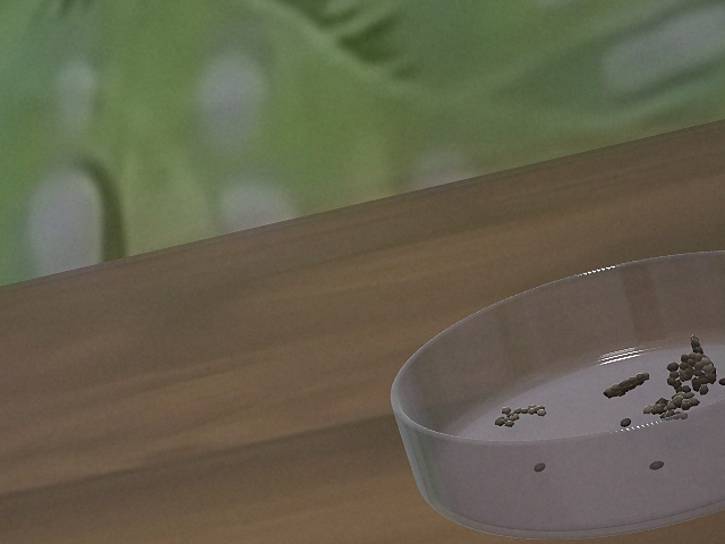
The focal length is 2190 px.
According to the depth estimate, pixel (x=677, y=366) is 42 centimetres from the camera.
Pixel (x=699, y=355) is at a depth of 42 centimetres.
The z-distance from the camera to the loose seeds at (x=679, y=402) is 41 centimetres.
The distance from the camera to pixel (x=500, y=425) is 43 centimetres.
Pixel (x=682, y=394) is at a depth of 41 centimetres.
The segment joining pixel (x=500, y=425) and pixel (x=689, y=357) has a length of 4 centimetres.
